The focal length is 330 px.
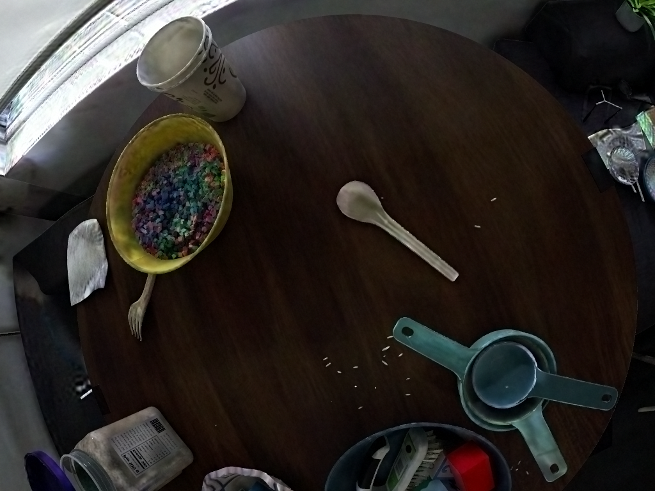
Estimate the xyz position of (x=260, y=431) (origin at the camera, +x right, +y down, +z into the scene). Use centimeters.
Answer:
(-7.8, 21.6, 33.9)

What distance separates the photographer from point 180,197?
355 millimetres

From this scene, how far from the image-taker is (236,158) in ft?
1.226

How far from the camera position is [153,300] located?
38.5 cm

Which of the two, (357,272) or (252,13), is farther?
(252,13)

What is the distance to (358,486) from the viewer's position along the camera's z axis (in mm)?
271

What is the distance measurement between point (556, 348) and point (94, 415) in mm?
1445

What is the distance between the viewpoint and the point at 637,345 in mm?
1062

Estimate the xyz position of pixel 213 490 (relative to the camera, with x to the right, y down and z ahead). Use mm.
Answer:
(-142, 304, 318)

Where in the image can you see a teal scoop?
[497, 380]

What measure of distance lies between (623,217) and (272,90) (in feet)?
1.448

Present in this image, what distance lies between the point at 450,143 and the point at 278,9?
2.244ft

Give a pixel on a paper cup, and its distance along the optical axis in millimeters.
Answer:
(207,93), 308 millimeters

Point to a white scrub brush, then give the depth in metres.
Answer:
(414, 444), 0.266 metres

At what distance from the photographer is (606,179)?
0.274m

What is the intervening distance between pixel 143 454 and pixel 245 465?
126 millimetres

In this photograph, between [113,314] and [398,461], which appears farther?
[113,314]

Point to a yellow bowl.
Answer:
(164, 127)

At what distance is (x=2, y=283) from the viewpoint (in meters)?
0.985

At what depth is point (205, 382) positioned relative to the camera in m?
0.359

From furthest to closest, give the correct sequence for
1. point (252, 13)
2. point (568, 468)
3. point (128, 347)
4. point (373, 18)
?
point (252, 13) → point (128, 347) → point (373, 18) → point (568, 468)
